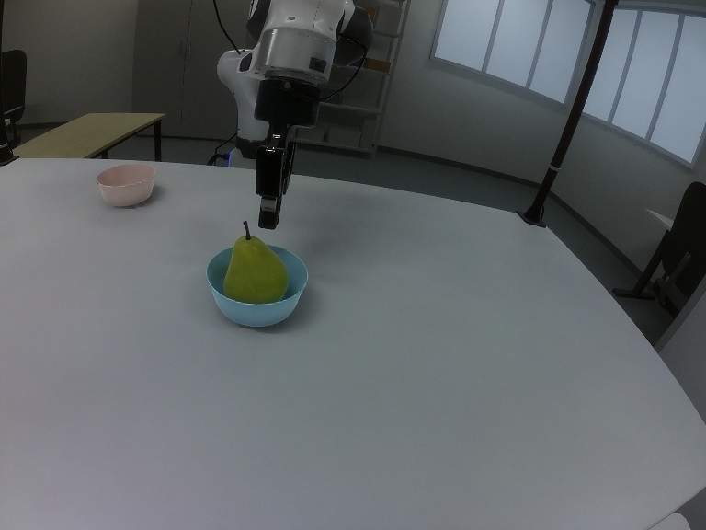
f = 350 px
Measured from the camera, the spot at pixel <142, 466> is 220 millimeters away.
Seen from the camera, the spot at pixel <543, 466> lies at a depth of 285 millimeters.
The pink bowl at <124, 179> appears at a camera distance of 590 millimeters.
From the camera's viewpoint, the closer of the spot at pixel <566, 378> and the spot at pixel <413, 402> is the spot at pixel <413, 402>.
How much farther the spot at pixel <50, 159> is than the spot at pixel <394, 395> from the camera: 320 millimeters.
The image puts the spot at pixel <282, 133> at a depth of 355 millimeters.
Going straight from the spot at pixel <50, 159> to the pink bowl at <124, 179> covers 371 millimeters.
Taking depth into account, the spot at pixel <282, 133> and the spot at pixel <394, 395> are 298 millimeters apart.
